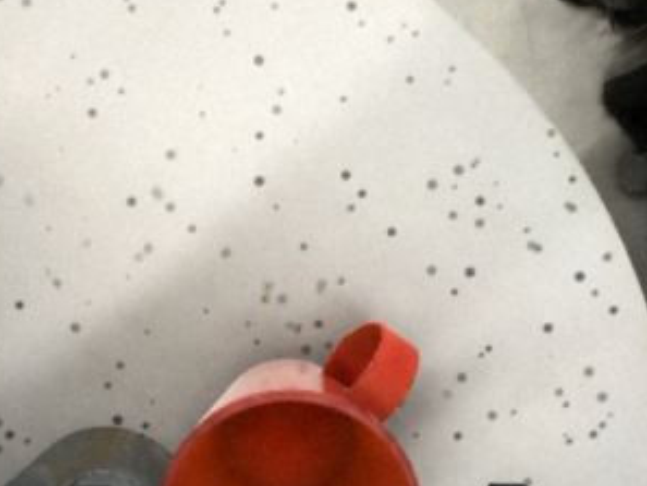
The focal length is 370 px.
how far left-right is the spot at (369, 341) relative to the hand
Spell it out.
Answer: Two centimetres right.
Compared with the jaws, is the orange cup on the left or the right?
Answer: Left.
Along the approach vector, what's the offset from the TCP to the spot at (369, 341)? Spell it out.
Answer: Two centimetres.
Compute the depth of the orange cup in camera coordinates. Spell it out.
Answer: Twelve centimetres.
